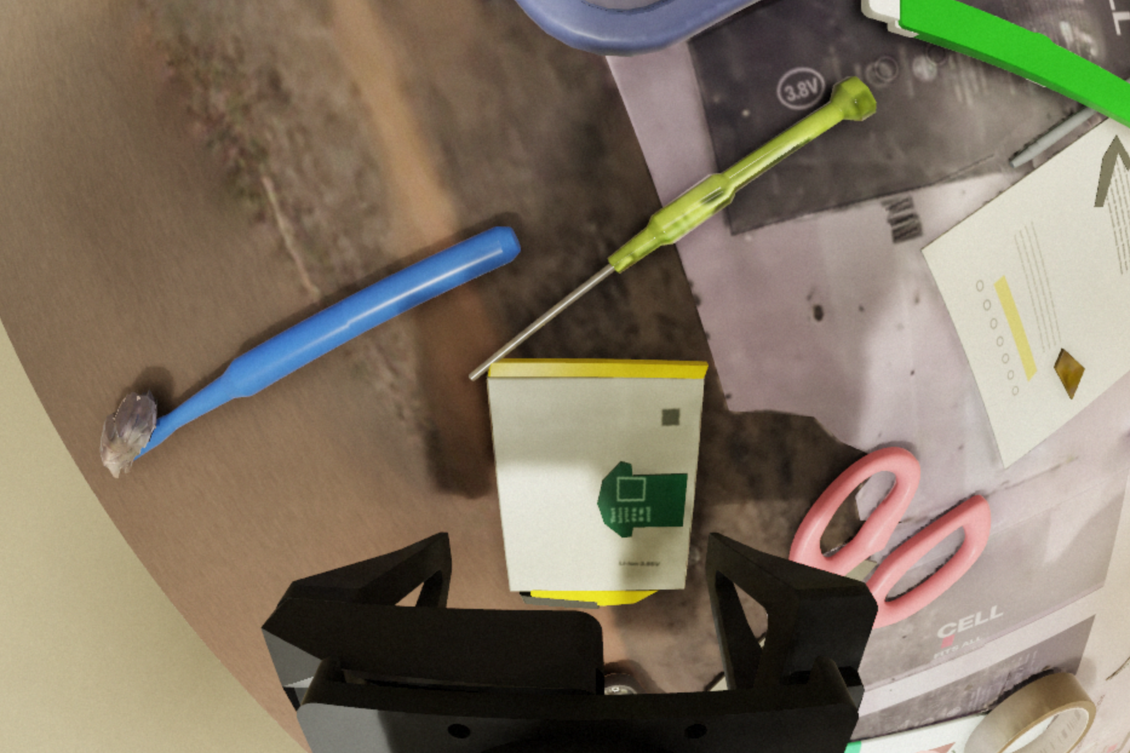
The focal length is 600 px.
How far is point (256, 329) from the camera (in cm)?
18.9
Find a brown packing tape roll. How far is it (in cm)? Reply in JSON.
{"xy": [1062, 699], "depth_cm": 24.9}
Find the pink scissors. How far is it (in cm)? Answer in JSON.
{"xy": [870, 538], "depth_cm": 21.5}
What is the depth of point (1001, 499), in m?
0.21
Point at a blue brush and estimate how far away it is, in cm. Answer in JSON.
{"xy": [139, 431], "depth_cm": 18.7}
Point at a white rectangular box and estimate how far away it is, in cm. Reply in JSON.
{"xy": [571, 532], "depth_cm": 21.9}
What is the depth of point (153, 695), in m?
0.23
